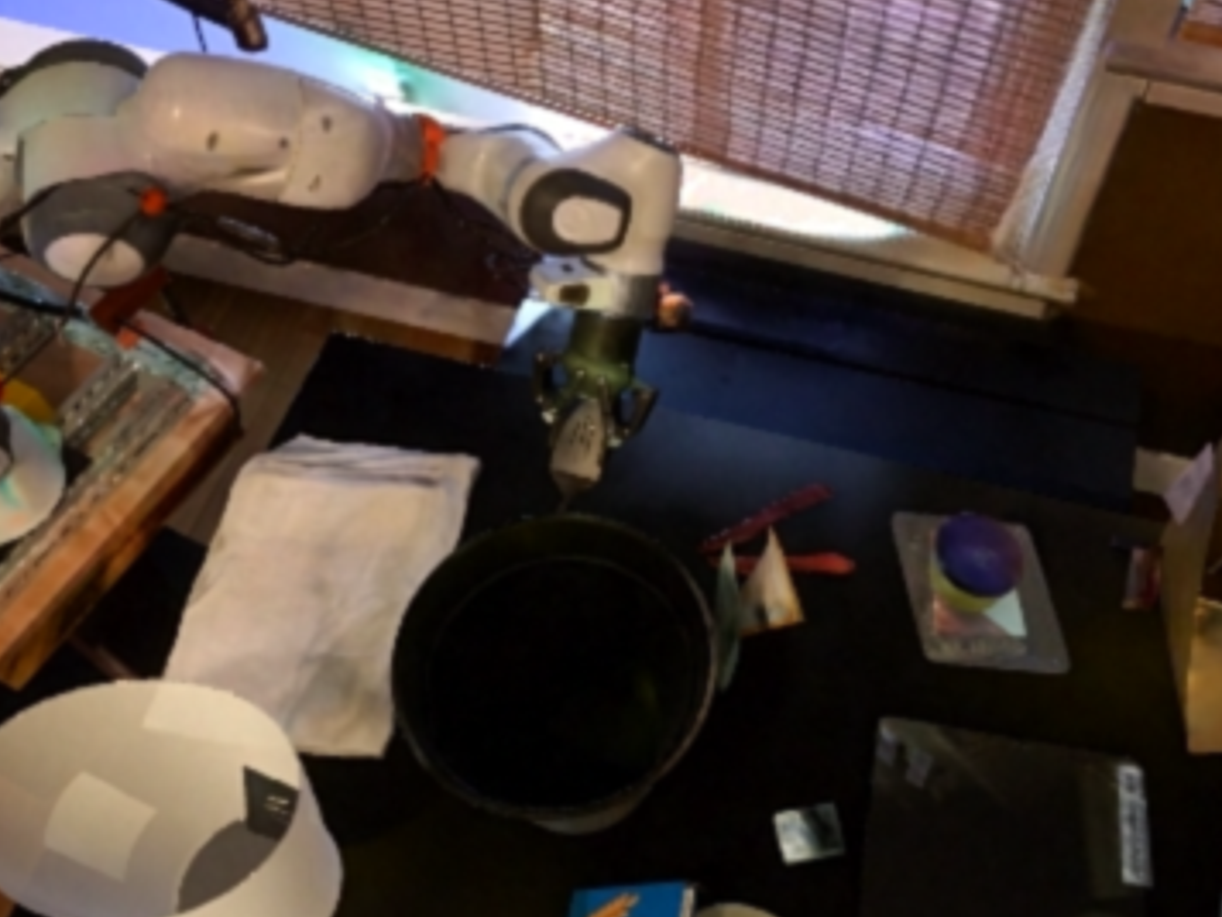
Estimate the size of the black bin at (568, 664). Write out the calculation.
Real span ≈ 27.8 cm
Edges: (441, 782), (670, 553)
Span in the image = √((670 − 441)² + (782 − 553)²) = 324 px
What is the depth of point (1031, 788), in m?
1.252
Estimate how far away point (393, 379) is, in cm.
151.3
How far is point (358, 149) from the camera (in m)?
1.005
